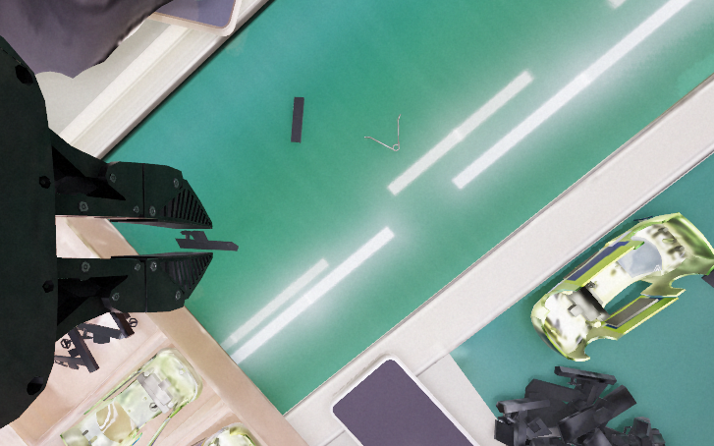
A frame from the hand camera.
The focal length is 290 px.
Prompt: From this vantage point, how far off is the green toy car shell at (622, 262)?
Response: Approximately 29 centimetres.

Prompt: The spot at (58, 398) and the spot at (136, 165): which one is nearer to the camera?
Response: The spot at (136, 165).

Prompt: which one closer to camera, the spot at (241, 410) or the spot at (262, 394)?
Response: The spot at (241, 410).

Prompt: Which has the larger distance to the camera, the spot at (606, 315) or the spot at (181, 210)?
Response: The spot at (606, 315).

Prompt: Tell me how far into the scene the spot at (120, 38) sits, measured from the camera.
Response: Approximately 22 centimetres.

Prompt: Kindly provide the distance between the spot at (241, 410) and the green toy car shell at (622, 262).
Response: Approximately 34 centimetres.

